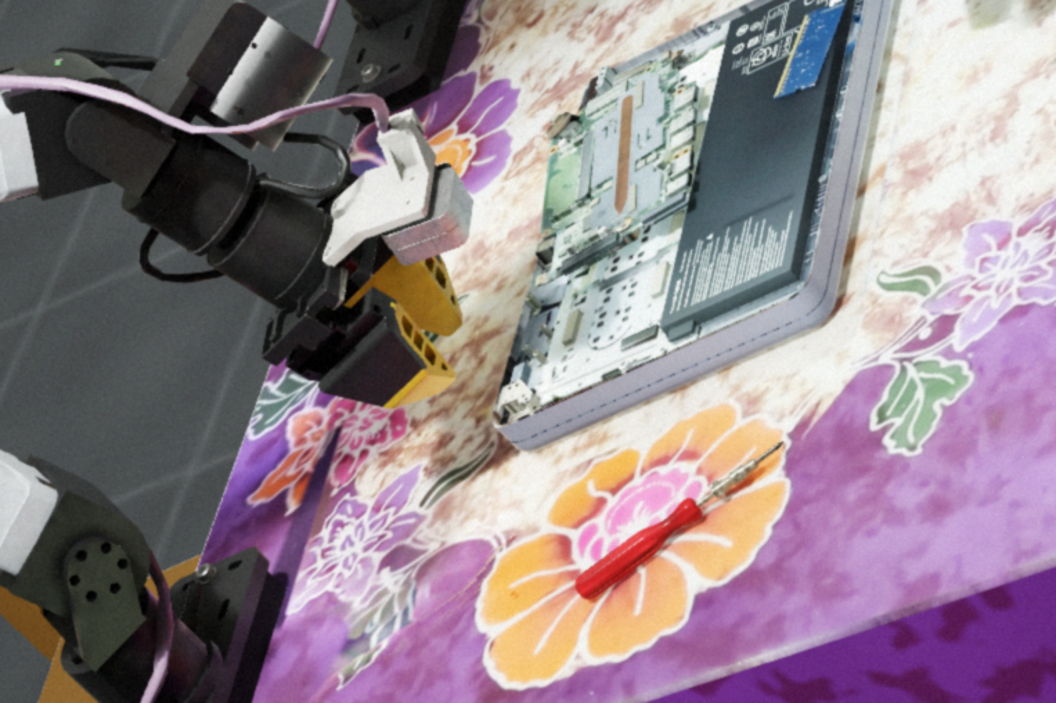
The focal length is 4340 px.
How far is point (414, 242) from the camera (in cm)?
226.6
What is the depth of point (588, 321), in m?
2.362
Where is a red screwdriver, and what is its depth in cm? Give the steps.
Position in the image: (608, 573)
Endpoints: (578, 593), (783, 442)
Span in the image = sqrt((783 - 578)**2 + (593 - 442)**2) = 255 px
True span ~ 13.0 cm
Depth = focal length * true span / span in the image = 4340 * 13.0 / 255 = 221.3 cm
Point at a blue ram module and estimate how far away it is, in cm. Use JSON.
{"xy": [822, 20], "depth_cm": 240.9}
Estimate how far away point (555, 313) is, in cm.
239.7
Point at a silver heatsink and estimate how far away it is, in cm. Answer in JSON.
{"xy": [635, 186], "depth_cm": 240.0}
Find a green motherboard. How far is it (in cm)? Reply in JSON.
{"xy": [570, 198], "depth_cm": 245.3}
